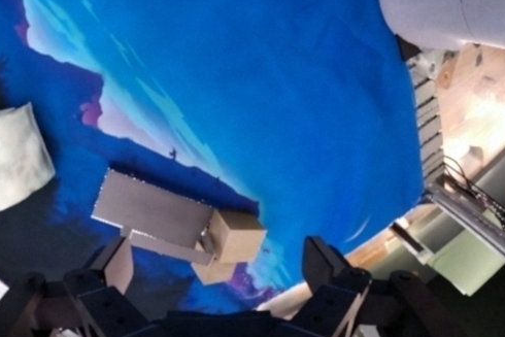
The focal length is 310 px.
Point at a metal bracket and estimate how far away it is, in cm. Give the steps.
Pixel: (176, 232)
Edge pixels: (99, 195), (210, 237)
Apparent size = √((210 - 99)² + (237 - 195)²) = 119 px
Actual size ≈ 17.7 cm
Distance from the camera = focal length × actual size / apparent size = 310 × 17.7 / 119 = 46.1 cm
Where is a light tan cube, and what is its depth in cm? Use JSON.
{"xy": [241, 232], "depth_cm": 41.8}
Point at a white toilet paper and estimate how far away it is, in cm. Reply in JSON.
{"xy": [12, 141], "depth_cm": 30.4}
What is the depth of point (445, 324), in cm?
6.6
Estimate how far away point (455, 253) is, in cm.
78.6
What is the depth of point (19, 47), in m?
0.306
